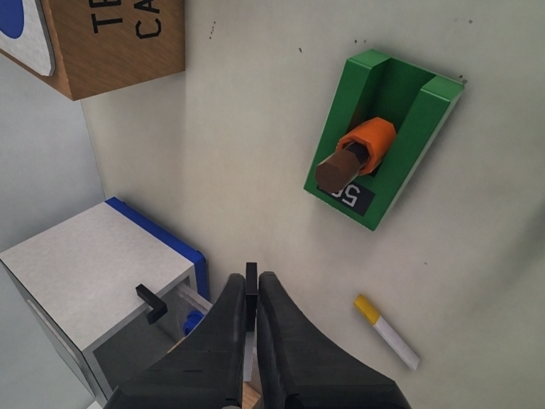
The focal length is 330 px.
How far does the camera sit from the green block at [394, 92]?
Roughly 0.195 m from the viewpoint.
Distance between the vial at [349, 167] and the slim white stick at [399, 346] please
Estimated: 0.194 m.
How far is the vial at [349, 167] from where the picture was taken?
About 0.165 m.
